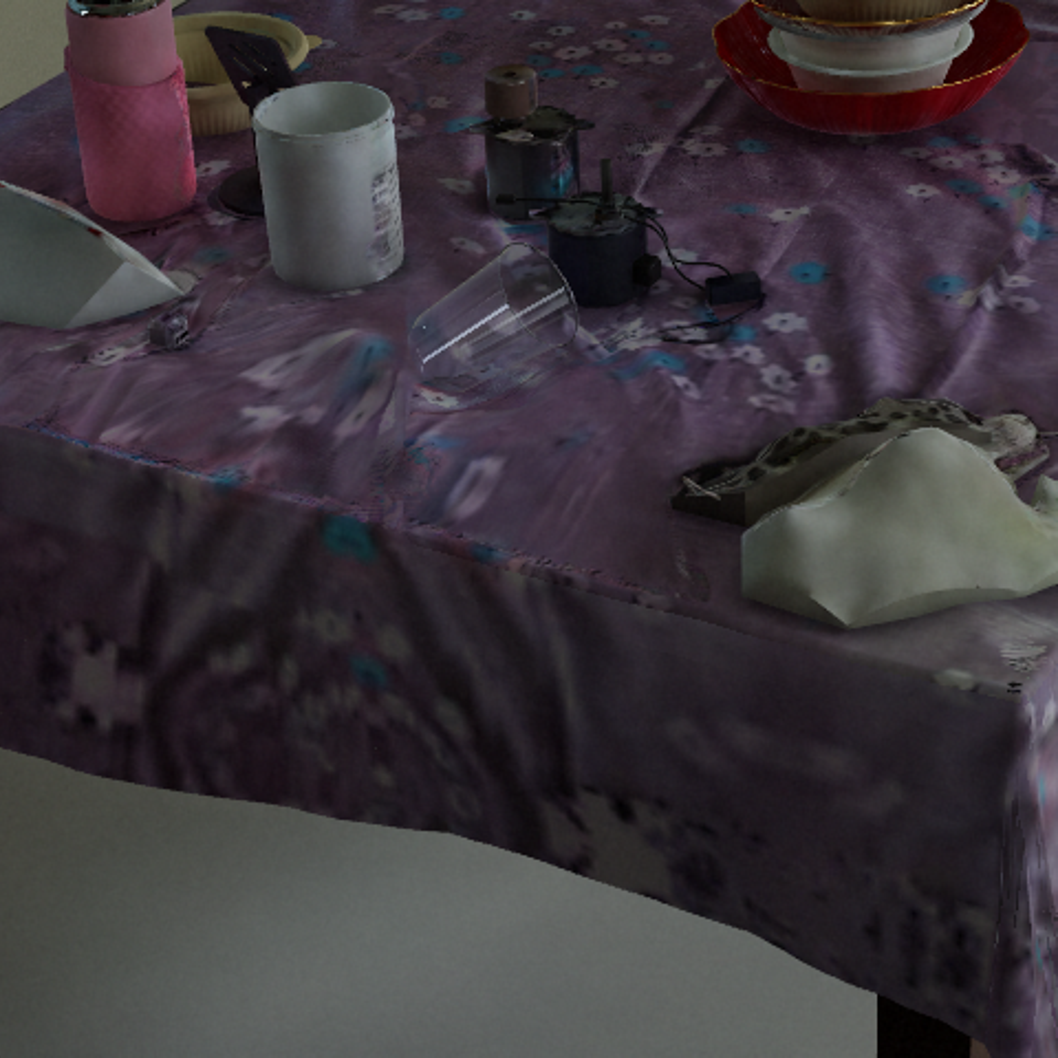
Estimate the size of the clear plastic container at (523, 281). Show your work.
Actual size ≈ 9.8 cm
Edges: (430, 381), (562, 275)
Size in pixels = sqrt((562 - 430)^2 + (381 - 275)^2) = 169 px
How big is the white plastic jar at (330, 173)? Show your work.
Actual size ≈ 13.4 cm
Edges: (317, 81), (347, 288)
Size in pixels = sqrt((347 - 317)^2 + (288 - 81)^2) = 209 px
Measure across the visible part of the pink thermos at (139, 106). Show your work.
Actual size ≈ 7.4 cm
Edges: (75, 114), (186, 101)
Size in pixels = sqrt((186 - 75)^2 + (114 - 101)^2) = 112 px
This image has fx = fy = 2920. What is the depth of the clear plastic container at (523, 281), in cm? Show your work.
Depth = focal length * actual size / size in pixels = 2920 * 9.8 / 169 = 169.3 cm
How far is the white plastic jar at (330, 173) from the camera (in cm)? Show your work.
Depth = focal length * actual size / size in pixels = 2920 * 13.4 / 209 = 187.2 cm
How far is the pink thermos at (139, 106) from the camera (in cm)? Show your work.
Depth = focal length * actual size / size in pixels = 2920 * 7.4 / 112 = 192.9 cm
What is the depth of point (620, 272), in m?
1.761
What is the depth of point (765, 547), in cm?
146.5
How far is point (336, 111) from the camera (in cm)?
184.6
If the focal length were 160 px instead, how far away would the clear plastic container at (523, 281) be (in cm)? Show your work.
Depth = focal length * actual size / size in pixels = 160 * 9.8 / 169 = 9.3 cm
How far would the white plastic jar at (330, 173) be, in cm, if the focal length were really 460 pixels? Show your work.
Depth = focal length * actual size / size in pixels = 460 * 13.4 / 209 = 29.5 cm
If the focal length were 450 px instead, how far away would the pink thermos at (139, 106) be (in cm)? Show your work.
Depth = focal length * actual size / size in pixels = 450 * 7.4 / 112 = 29.7 cm
